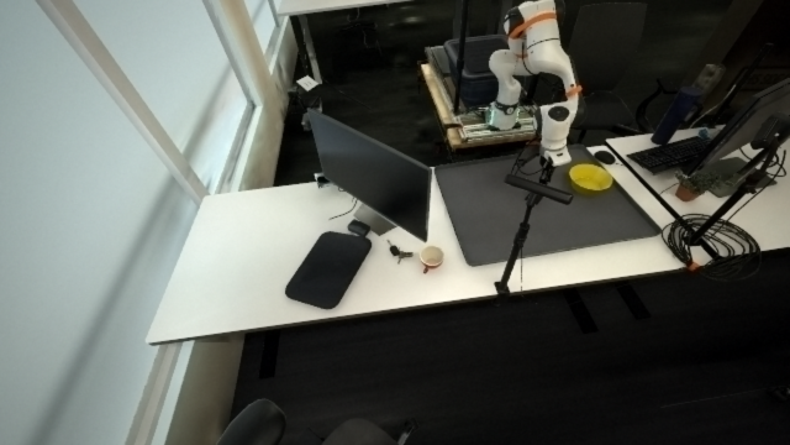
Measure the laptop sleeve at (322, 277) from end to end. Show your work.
Real span ≈ 33.8 cm
Opposite edges: (307, 303), (348, 234)
Span in pixels = √((348 − 307)² + (303 − 234)²) = 80 px
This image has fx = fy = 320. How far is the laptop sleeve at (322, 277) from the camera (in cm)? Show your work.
Depth = focal length × real span ÷ span in pixels = 320 × 33.8 ÷ 80 = 135.2 cm
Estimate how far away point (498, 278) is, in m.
1.21
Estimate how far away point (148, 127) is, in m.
1.43
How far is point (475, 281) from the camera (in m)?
1.21
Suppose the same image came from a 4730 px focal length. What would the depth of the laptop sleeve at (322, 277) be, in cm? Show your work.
Depth = focal length × real span ÷ span in pixels = 4730 × 33.8 ÷ 80 = 1998.4 cm
